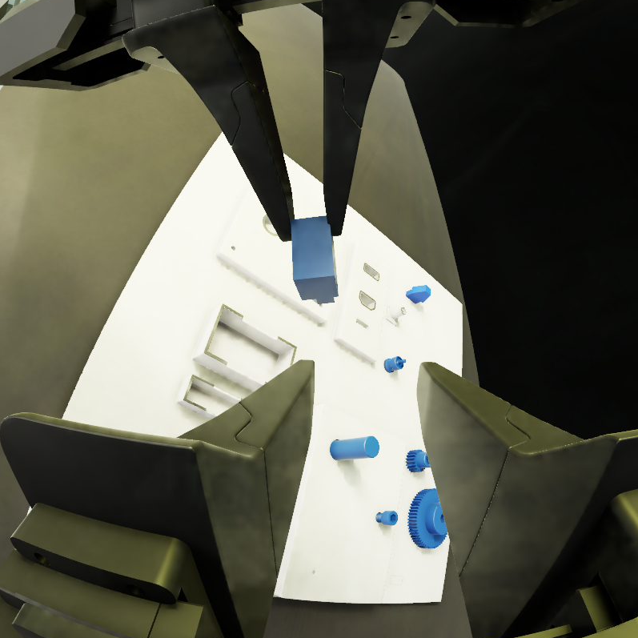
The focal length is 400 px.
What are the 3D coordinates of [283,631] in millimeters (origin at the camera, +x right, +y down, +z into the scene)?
(-26, 233, 236)

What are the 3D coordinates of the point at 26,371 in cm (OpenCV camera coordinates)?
(-17.1, 3.3, 19.0)

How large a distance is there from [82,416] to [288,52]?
523mm

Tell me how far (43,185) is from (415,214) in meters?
0.463

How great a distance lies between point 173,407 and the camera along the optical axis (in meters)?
0.241

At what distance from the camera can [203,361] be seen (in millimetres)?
259

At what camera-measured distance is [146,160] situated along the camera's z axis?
11.28 inches

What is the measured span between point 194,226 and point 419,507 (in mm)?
316

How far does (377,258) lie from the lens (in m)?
0.421

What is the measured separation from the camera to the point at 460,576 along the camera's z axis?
0.228ft

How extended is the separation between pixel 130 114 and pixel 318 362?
26.7 centimetres

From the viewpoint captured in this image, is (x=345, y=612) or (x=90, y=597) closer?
(x=90, y=597)

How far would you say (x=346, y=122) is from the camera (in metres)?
0.102

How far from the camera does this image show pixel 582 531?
0.039 meters

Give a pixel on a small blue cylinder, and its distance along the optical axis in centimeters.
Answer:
(351, 450), 27.9 centimeters

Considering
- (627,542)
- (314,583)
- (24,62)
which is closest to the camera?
(627,542)

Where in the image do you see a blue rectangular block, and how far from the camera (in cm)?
[312, 285], 12.0 cm

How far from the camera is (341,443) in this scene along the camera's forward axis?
29.0 centimetres
